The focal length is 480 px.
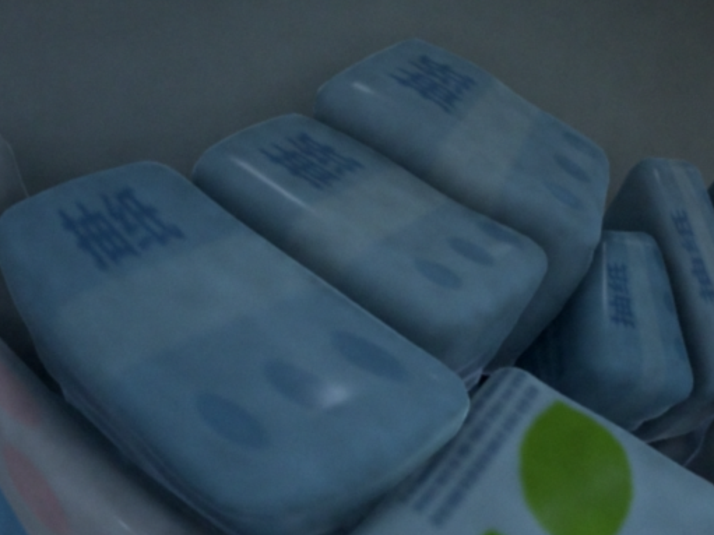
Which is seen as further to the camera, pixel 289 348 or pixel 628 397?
pixel 628 397

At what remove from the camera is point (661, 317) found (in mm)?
140

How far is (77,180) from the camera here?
0.113m

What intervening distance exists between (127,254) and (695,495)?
15.7 cm

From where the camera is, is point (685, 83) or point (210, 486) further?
point (685, 83)

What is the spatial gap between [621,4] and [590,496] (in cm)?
26.0

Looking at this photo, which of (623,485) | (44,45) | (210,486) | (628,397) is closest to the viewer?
(210,486)

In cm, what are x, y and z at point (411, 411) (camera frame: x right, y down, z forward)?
(1.0, 2.8, 8.9)

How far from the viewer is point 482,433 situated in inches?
4.34

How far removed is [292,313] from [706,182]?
338mm

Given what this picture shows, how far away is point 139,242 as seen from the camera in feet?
0.345

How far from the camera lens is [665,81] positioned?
0.805ft

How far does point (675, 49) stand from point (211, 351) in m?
0.314

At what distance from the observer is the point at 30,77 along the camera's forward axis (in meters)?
0.177

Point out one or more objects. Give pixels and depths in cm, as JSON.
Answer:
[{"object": "tissue pack", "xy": [306, 442], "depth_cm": 8.3}]

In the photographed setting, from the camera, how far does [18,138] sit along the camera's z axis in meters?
0.187

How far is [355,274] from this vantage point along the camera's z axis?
0.123 m

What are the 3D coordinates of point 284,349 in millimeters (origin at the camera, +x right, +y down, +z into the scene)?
(-14, 16, 93)
